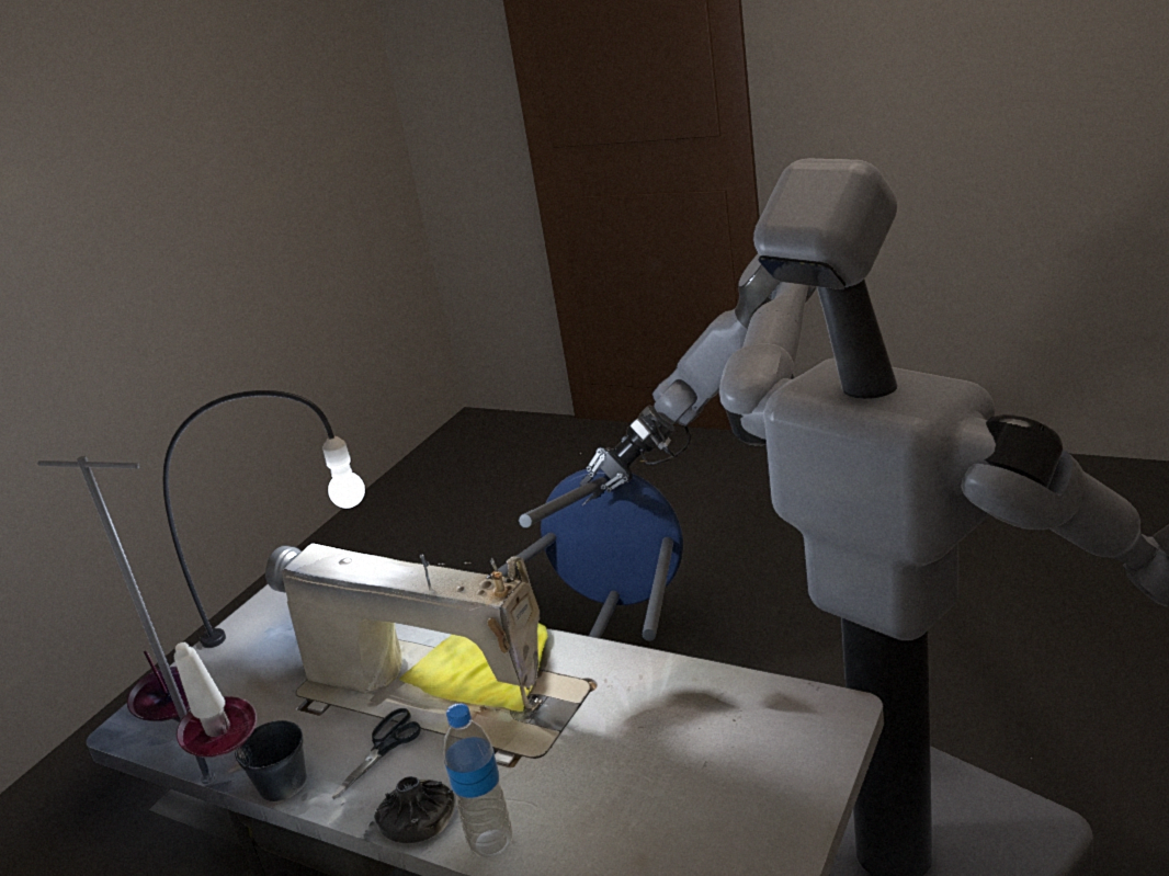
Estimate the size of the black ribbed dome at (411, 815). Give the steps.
Actual size ≈ 10.1 cm
Opposite edges: (396, 841), (433, 780)
Size in the image = √((433 - 396)² + (841 - 780)²) = 71 px
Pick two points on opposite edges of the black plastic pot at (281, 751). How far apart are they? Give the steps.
Actual size ≈ 11.6 cm
Opposite edges: (257, 727), (299, 790)
Size in the image = √((299 - 257)² + (790 - 727)²) = 76 px
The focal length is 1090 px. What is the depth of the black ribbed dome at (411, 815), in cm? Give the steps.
Distance from the camera = focal length · actual size / size in the image = 1090 · 10.1 / 71 = 155.1 cm
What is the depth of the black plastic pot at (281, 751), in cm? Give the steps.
Distance from the camera = focal length · actual size / size in the image = 1090 · 11.6 / 76 = 166.4 cm
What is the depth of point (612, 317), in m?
4.128
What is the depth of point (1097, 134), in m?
3.070
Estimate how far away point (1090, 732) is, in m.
2.462
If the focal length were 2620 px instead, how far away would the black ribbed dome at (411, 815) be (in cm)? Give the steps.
Distance from the camera = focal length · actual size / size in the image = 2620 · 10.1 / 71 = 372.7 cm
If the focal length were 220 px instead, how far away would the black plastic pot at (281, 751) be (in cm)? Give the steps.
Distance from the camera = focal length · actual size / size in the image = 220 · 11.6 / 76 = 33.6 cm
